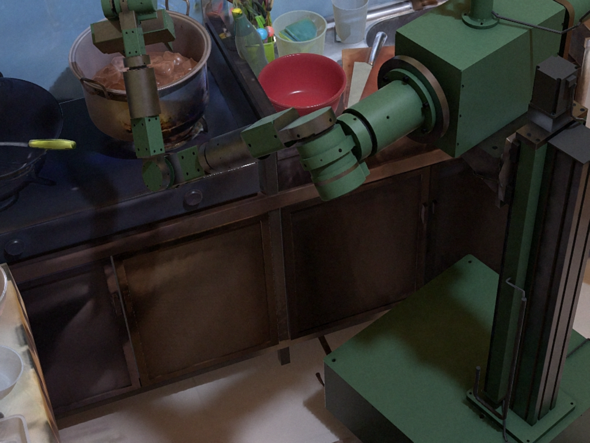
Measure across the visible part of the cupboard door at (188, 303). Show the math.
Physical size ≈ 36.5 cm
Endpoints: (126, 321), (274, 279)
Apparent size = √((274 - 126)² + (321 - 279)²) = 154 px
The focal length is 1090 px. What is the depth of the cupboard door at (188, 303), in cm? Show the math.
Depth = focal length · physical size / apparent size = 1090 · 36.5 / 154 = 258.3 cm
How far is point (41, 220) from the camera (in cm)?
228.1
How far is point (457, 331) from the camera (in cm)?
264.5
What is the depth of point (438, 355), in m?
2.598
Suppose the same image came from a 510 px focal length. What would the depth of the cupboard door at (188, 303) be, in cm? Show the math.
Depth = focal length · physical size / apparent size = 510 · 36.5 / 154 = 120.9 cm
